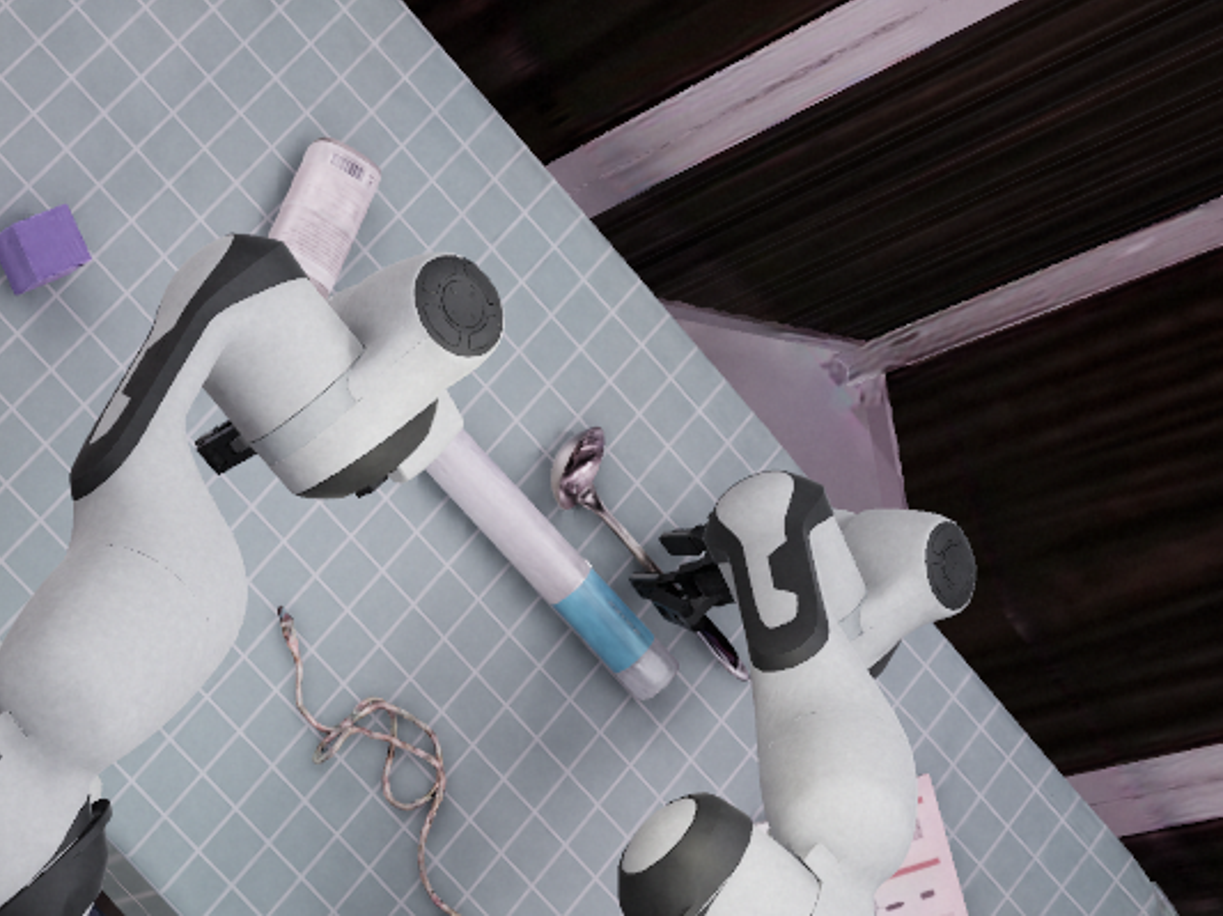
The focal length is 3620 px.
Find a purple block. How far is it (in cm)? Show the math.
Pixel: (40, 239)
Endpoints: (2, 266), (79, 231)
Span in pixels = sqrt((79 - 2)^2 + (266 - 231)^2) = 85 px
Actual span ≈ 6.8 cm
Distance = focal length * actual span / span in pixels = 3620 * 6.8 / 85 = 289.6 cm
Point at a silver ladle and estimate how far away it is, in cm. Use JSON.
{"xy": [567, 471], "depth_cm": 306.5}
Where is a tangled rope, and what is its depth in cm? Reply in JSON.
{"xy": [285, 618], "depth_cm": 290.4}
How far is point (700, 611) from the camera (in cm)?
295.6
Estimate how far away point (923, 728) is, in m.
3.195
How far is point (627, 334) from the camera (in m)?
3.127
